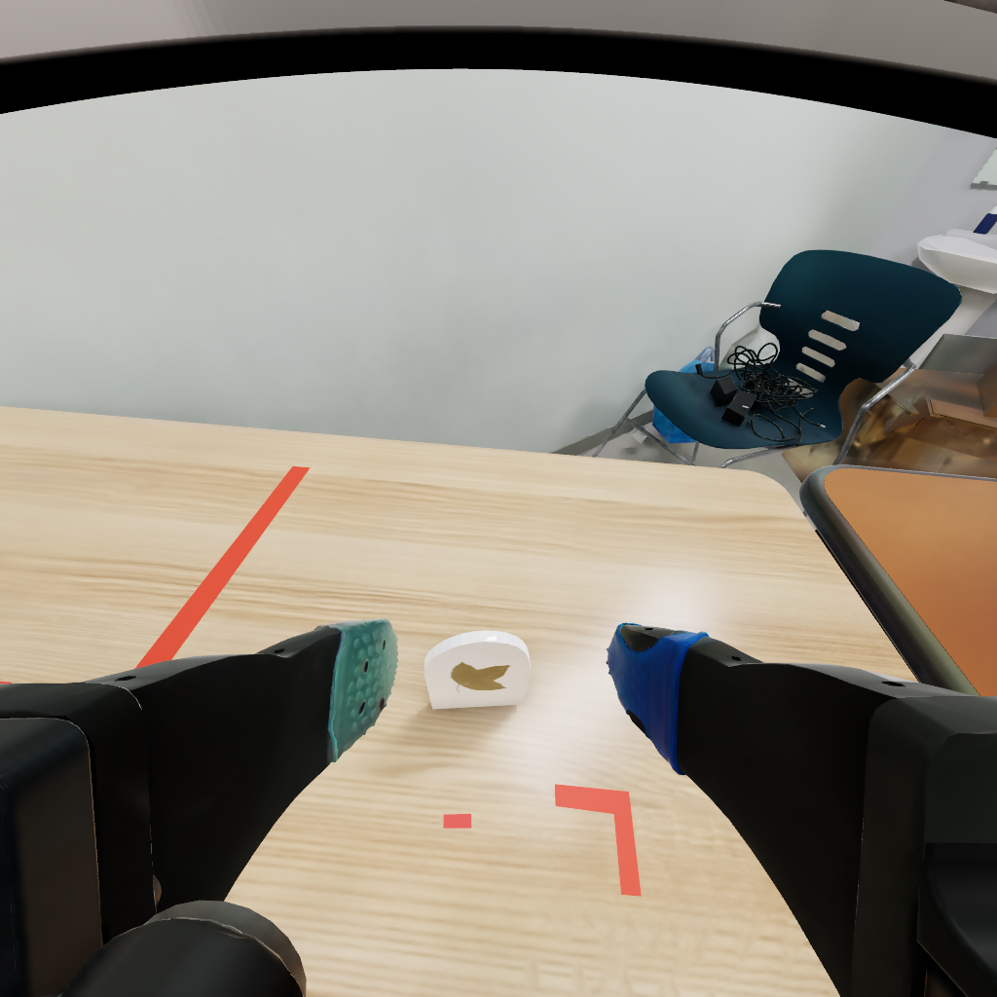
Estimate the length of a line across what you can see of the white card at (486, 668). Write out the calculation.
Actual size ≈ 5.8 cm
Endpoints: (424, 671), (530, 666)
Apparent size = √((530 - 424)² + (671 - 666)²) = 106 px
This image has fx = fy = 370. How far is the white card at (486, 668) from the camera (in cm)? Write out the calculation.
Depth = focal length · actual size / apparent size = 370 · 5.8 / 106 = 20.2 cm
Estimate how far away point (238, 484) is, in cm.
38.4
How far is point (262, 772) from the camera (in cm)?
6.7
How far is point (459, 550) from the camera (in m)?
0.334
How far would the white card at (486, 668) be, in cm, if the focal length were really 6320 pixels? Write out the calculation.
Depth = focal length · actual size / apparent size = 6320 · 5.8 / 106 = 345.8 cm
